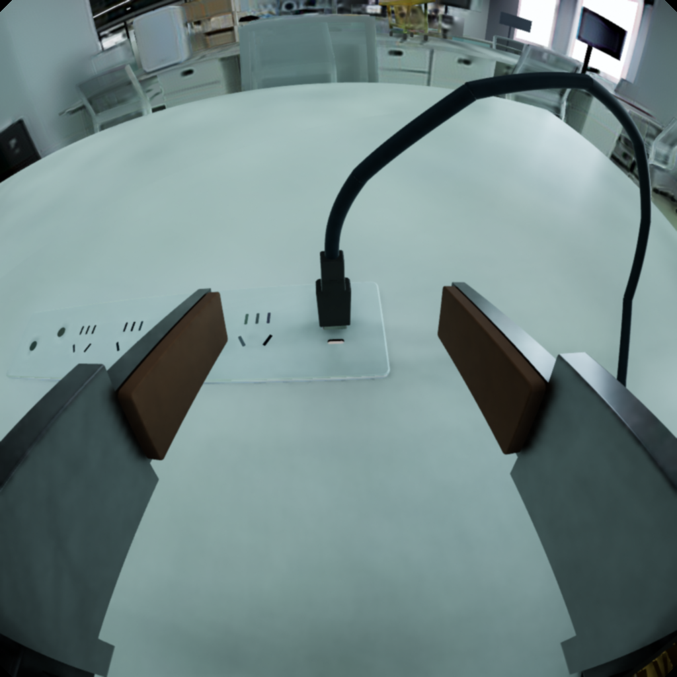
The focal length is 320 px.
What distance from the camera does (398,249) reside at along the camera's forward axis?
0.670 ft

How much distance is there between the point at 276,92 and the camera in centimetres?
46.7

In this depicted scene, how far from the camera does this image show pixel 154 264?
20.6 cm

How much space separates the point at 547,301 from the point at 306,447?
17.2 centimetres

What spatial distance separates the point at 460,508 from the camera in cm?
11.8

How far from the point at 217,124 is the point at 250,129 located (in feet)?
0.258

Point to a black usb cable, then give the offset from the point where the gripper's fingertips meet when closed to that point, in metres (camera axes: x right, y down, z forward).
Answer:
(420,123), offset (0.024, -0.050, -0.014)

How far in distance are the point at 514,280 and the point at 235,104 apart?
0.532m

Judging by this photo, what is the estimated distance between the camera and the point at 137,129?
0.430 m

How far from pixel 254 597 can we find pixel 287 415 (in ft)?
0.276

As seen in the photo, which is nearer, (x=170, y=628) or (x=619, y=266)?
(x=170, y=628)

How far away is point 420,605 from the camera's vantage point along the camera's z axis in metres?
0.096

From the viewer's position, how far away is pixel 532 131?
0.374m

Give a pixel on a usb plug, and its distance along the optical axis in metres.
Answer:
(332, 281), 0.135 metres

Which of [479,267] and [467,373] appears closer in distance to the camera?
[467,373]

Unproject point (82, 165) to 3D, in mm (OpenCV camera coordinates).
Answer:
(-430, -291, 370)

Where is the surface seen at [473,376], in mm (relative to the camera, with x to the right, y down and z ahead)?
(28, 8, 63)

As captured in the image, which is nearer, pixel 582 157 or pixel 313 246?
pixel 313 246

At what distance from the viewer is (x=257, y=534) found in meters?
0.115
